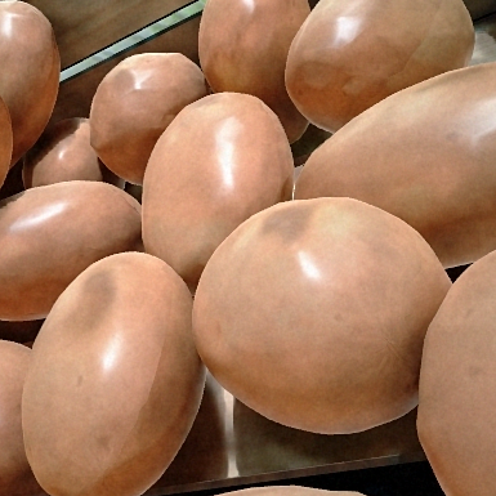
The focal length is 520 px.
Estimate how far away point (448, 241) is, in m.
0.133
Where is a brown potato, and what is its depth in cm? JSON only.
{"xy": [311, 345], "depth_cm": 8.5}
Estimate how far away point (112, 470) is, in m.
0.110
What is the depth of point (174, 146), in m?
0.190
